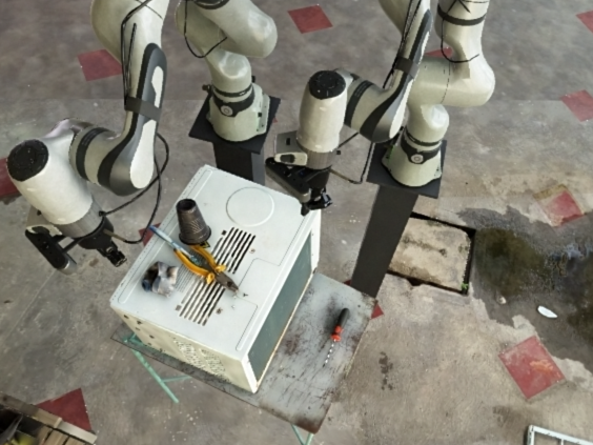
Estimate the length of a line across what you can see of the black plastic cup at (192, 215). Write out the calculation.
True span ≈ 11.1 cm
Endpoints: (191, 199), (196, 245)
Apparent span = √((196 - 191)² + (245 - 199)²) = 46 px
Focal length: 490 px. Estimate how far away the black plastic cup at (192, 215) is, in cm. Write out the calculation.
Distance = focal length × true span / apparent span = 490 × 11.1 / 46 = 118.2 cm
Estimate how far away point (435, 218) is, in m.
2.693
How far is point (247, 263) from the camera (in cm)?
120.4
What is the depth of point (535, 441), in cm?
221.7
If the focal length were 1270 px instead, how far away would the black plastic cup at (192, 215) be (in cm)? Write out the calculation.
Distance = focal length × true span / apparent span = 1270 × 11.1 / 46 = 306.5 cm
